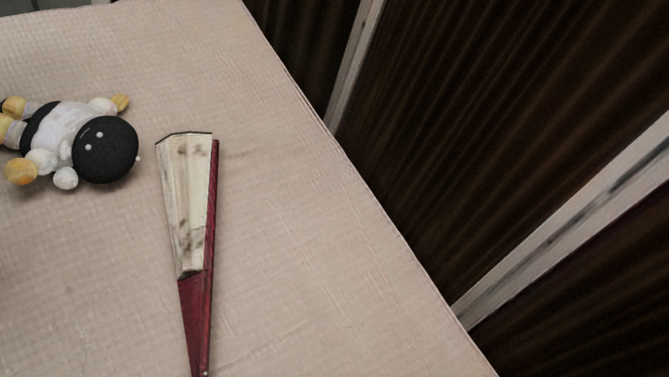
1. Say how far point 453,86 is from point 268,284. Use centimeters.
48.8cm or so.
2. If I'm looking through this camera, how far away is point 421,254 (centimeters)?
Maybe 113.9cm.
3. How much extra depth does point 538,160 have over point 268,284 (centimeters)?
Just about 17.3cm.
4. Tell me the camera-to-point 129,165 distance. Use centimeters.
Roughly 62.3cm from the viewpoint.
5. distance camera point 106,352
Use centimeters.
Roughly 53.7cm.
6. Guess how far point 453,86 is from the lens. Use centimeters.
I'd say 90.1cm.
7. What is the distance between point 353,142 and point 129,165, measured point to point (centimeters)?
Somewhere around 69.2cm.
